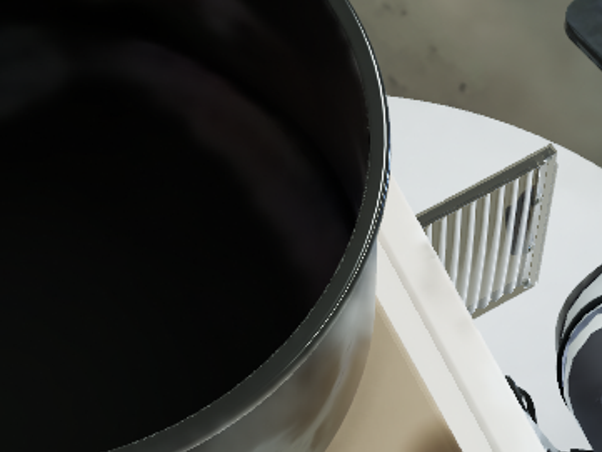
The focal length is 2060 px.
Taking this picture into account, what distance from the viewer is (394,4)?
2.925m

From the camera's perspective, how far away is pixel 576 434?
1.830 metres

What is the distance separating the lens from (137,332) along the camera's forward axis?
0.815 m

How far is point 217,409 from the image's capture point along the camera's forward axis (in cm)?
65.5

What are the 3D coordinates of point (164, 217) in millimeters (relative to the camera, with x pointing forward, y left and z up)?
(838, 55, 4)

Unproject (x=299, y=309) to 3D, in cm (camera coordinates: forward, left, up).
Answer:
(81.7, 0.1, -3.3)

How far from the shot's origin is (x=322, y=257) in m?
0.827

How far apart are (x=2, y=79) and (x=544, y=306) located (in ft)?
3.569

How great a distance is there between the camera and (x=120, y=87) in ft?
2.846

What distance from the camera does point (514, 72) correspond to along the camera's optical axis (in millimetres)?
2866

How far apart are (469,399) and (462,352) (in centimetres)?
2.4

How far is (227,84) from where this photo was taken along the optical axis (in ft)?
2.815

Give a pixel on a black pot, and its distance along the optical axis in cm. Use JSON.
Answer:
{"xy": [7, 241], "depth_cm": 83.5}
